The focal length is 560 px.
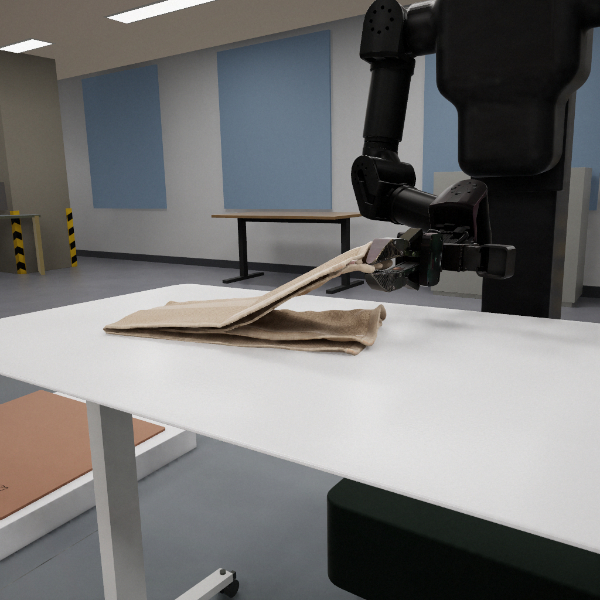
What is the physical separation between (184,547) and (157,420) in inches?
49.13

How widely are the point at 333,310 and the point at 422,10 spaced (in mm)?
653

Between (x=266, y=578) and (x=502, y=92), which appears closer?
(x=502, y=92)

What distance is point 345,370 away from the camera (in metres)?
0.633

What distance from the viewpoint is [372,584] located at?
45.92 inches

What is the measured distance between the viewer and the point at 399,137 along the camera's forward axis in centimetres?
118.0

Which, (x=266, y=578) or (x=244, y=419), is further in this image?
(x=266, y=578)

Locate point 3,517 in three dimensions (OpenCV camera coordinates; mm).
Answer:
(-840, 616, 1575)

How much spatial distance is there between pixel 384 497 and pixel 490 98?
33.26 inches

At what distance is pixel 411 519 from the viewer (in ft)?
3.710

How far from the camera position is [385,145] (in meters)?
1.171

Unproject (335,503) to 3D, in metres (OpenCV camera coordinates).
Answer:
(0.076, 0.437, 1.195)

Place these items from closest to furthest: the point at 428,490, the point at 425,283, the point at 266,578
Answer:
1. the point at 428,490
2. the point at 425,283
3. the point at 266,578

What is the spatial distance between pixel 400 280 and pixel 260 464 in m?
1.444

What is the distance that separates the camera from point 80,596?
1.402 meters

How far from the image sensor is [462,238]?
90.6 cm

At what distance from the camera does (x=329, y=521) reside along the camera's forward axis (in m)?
1.220
